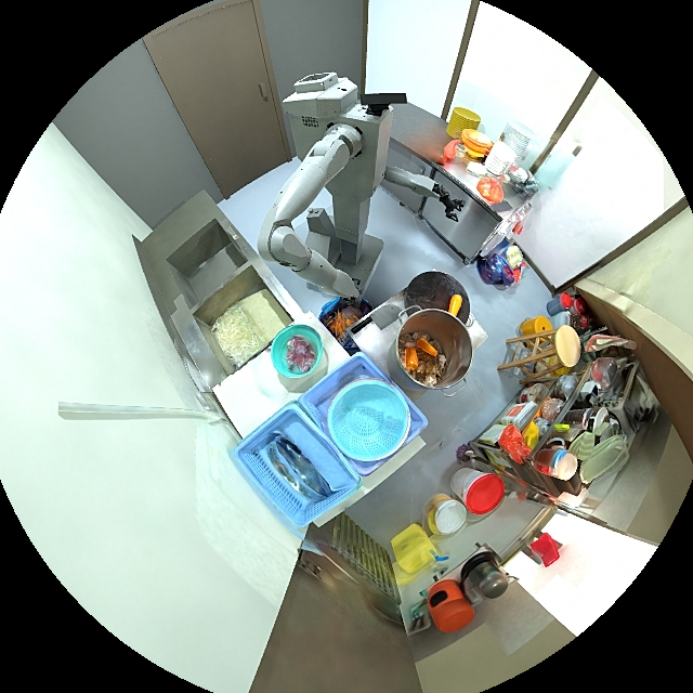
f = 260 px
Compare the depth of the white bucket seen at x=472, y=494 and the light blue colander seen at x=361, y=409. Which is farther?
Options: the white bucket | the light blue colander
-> the white bucket
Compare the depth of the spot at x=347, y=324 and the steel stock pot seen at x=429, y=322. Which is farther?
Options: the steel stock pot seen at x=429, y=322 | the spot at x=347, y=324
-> the spot at x=347, y=324
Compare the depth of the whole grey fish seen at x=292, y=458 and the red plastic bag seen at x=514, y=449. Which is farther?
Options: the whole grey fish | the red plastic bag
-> the red plastic bag
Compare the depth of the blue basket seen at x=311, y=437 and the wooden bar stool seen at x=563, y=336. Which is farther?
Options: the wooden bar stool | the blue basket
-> the wooden bar stool
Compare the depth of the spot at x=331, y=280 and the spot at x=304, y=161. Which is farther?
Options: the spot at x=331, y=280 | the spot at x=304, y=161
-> the spot at x=331, y=280
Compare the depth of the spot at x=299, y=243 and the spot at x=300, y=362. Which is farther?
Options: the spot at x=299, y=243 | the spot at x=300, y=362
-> the spot at x=300, y=362
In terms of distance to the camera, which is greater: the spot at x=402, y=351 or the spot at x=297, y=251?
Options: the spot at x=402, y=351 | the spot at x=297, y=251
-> the spot at x=402, y=351
